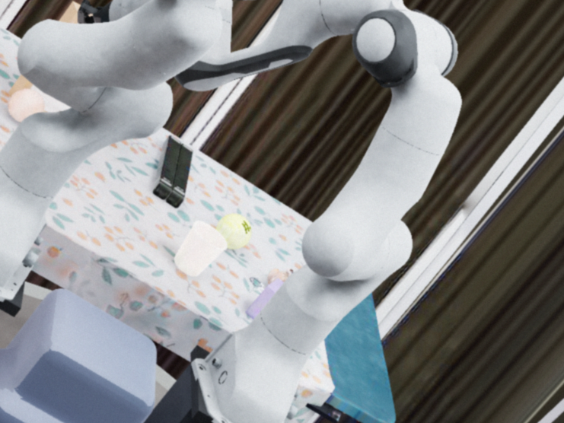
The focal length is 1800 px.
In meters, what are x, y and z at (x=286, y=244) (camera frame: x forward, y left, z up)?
(3.700, -0.009, -0.068)

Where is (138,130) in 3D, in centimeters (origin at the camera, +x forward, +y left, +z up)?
(274.8, 21.8, 12.3)

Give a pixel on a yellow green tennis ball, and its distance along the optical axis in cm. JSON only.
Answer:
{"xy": [237, 224], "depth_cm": 345.4}

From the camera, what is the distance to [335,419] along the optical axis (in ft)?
10.758

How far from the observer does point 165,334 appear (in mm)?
3188

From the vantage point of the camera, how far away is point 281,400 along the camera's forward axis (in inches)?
114.01

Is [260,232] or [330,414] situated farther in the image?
[260,232]

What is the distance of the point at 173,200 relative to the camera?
11.389ft

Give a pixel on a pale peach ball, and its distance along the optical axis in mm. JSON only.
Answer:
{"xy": [32, 101], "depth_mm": 3316}

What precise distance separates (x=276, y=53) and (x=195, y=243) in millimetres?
464

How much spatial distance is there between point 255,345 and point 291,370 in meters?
0.072

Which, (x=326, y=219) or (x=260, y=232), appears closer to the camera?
(x=326, y=219)

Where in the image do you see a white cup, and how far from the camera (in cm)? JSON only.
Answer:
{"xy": [202, 236], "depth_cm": 330.5}

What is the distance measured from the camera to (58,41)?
265.4 cm

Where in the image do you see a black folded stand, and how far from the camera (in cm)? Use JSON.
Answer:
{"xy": [173, 191], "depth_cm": 347.1}

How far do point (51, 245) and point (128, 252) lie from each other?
0.517 ft

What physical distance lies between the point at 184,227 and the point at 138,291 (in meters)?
0.317

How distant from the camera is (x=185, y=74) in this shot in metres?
3.009

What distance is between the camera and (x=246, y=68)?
9.771 ft

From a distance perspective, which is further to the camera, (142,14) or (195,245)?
(195,245)

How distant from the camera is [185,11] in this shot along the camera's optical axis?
2497 mm
